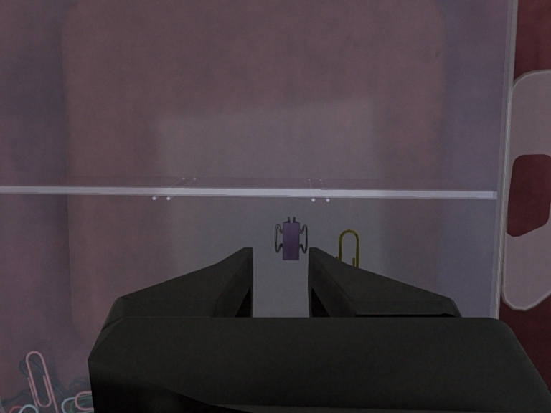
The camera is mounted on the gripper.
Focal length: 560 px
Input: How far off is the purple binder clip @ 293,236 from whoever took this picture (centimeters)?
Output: 19.3 cm.
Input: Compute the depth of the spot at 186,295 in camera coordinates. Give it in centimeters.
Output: 10.2 cm.
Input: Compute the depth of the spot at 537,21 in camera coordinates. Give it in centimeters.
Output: 19.4 cm.
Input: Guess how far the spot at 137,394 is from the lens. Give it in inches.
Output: 3.4 in.
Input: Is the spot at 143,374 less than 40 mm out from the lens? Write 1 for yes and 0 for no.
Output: 0
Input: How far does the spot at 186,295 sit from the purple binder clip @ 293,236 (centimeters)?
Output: 9.4 cm.
